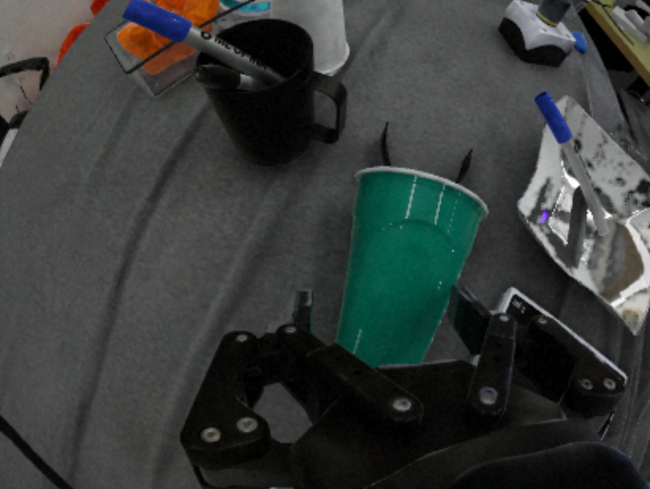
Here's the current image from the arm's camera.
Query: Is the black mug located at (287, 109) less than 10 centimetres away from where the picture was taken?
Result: no
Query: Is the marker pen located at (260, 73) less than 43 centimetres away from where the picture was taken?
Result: yes
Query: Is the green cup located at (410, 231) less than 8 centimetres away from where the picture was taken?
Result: no
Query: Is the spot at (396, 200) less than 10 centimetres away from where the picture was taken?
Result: no
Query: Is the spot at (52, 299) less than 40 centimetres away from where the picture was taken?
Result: yes
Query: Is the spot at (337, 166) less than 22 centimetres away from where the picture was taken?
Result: no
